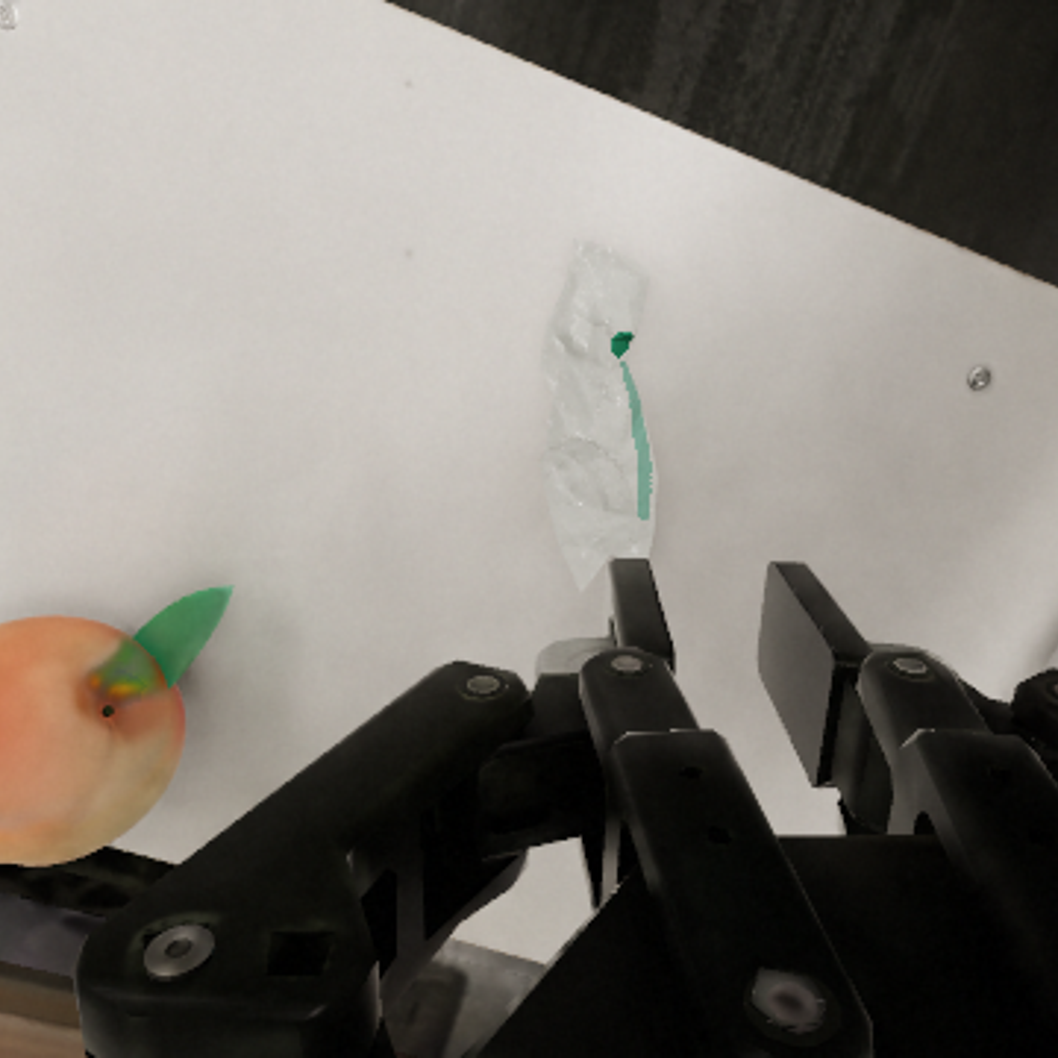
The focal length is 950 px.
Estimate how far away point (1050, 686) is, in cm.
11.9
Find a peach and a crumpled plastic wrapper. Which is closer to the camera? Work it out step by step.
Peach: pixel (4, 765), depth ≈ 25.0 cm
Crumpled plastic wrapper: pixel (615, 518), depth ≈ 29.6 cm
Compare the depths: 25.0 < 29.6
Closer: peach
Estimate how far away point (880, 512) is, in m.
0.31
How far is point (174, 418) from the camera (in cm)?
29.1
